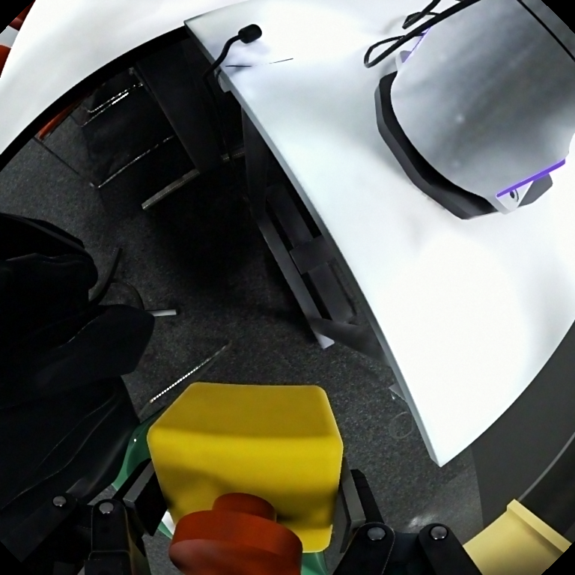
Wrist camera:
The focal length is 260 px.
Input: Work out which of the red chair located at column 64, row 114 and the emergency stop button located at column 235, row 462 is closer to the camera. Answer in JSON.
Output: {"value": "emergency stop button"}
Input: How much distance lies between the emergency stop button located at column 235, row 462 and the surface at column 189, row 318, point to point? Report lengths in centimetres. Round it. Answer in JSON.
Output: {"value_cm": 92}
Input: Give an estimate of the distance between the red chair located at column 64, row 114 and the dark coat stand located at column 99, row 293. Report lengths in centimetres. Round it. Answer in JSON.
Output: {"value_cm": 62}
